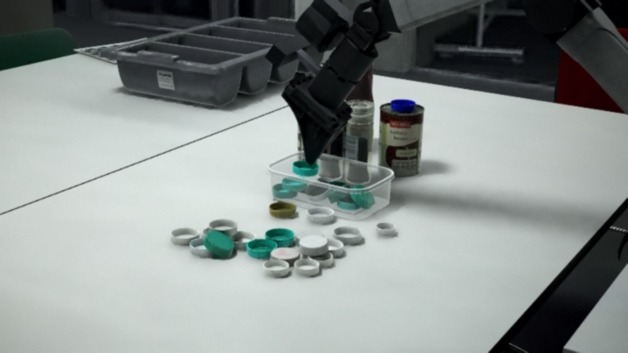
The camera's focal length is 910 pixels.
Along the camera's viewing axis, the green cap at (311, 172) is one hundred thirty-eight centimetres out.
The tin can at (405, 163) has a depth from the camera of one hundred fifty-two centimetres.
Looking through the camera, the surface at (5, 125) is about one hundred seventy-eight centimetres away.
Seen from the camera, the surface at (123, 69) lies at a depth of one hundred ninety-nine centimetres.
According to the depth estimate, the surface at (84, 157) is one hundred sixty centimetres from the camera.
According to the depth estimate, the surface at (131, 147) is one hundred sixty-six centimetres from the camera.
